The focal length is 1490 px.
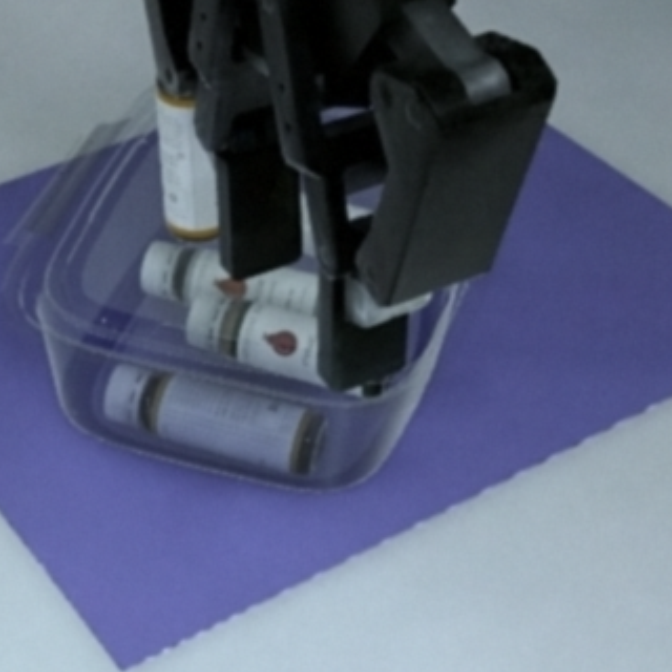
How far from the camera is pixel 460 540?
51.6 cm

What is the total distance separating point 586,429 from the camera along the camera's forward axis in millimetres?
559

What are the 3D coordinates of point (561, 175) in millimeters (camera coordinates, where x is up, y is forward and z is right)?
(71, 685, 99)

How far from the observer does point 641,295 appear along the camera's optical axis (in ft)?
2.042

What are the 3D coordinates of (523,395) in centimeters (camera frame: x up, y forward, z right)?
(-2.3, 57.1, 7.0)

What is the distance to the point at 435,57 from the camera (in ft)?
0.936

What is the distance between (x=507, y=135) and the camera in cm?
28.8

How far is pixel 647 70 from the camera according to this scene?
764 mm

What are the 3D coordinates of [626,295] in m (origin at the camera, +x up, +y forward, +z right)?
(0.016, 0.622, 0.117)

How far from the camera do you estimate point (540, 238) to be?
0.648 m

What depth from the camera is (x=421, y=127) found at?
280 mm

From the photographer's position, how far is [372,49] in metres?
0.300
